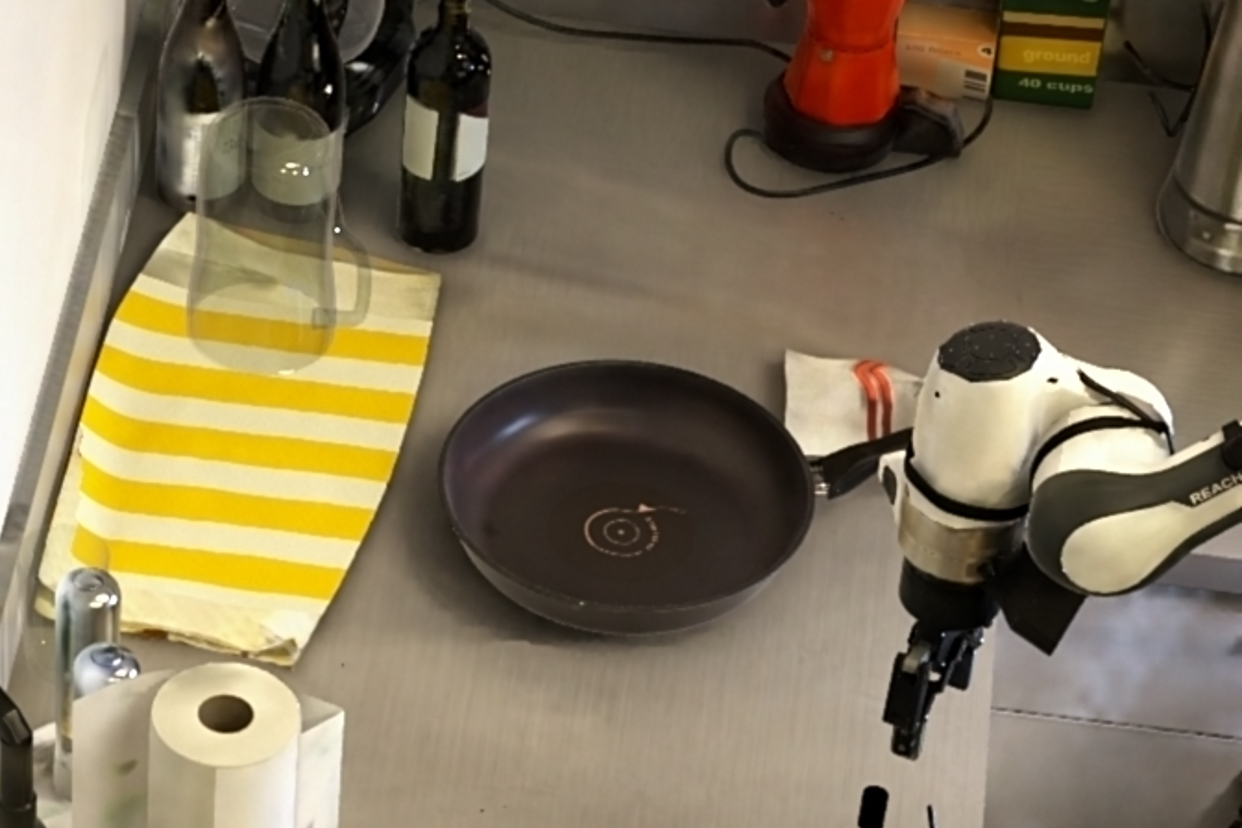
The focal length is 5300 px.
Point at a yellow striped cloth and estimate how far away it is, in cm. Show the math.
Location: (254, 499)
Endpoints: (87, 399), (387, 483)
Apparent span = √((387 - 87)² + (483 - 399)²) = 312 px
True span ≈ 26.6 cm
Depth = focal length · true span / apparent span = 5300 · 26.6 / 312 = 451.9 cm
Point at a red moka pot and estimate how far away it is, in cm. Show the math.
Location: (860, 24)
Endpoints: (796, 49), (896, 58)
Apparent span = √((896 - 796)² + (58 - 49)²) = 100 px
True span ≈ 8.9 cm
Depth = focal length · true span / apparent span = 5300 · 8.9 / 100 = 471.7 cm
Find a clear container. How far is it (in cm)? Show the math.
Location: (291, 231)
Endpoints: (279, 97), (279, 374)
Apparent span = 374 - 97 = 277 px
True span ≈ 24.0 cm
Depth = focal length · true span / apparent span = 5300 · 24.0 / 277 = 459.2 cm
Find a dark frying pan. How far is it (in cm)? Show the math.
Location: (573, 448)
Endpoints: (442, 450), (802, 542)
Apparent span = √((802 - 442)² + (542 - 450)²) = 372 px
True span ≈ 30.7 cm
Depth = focal length · true span / apparent span = 5300 · 30.7 / 372 = 437.4 cm
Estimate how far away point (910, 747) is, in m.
3.828
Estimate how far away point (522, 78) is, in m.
4.861
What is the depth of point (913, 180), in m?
4.775
